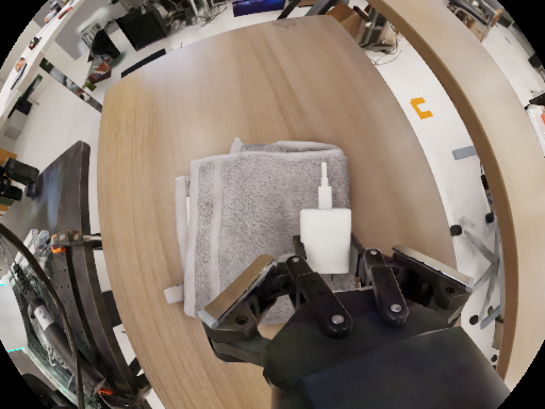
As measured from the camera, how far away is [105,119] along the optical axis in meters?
0.254

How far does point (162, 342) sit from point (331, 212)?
25.0 centimetres

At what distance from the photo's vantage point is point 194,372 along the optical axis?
188 mm

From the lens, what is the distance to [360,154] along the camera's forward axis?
219 mm

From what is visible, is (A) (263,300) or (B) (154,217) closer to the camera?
(A) (263,300)

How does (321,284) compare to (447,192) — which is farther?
(447,192)

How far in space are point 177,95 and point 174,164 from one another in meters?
0.109

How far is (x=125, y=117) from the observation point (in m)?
0.250

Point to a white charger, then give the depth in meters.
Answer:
(321, 224), 0.146 meters

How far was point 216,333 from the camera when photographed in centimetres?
7.1

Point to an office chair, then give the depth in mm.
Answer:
(497,254), 663 mm

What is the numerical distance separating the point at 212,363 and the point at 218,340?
0.600 feet

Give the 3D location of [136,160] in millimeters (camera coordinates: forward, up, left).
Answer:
(235, 59, 181)

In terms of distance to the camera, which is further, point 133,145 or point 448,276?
point 133,145

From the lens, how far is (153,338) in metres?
0.197

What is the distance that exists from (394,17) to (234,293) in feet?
0.812

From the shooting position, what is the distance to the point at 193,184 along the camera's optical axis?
20.9 centimetres

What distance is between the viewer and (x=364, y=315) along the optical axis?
0.075m

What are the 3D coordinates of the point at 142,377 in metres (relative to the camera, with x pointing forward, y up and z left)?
(0.223, -0.299, 0.225)
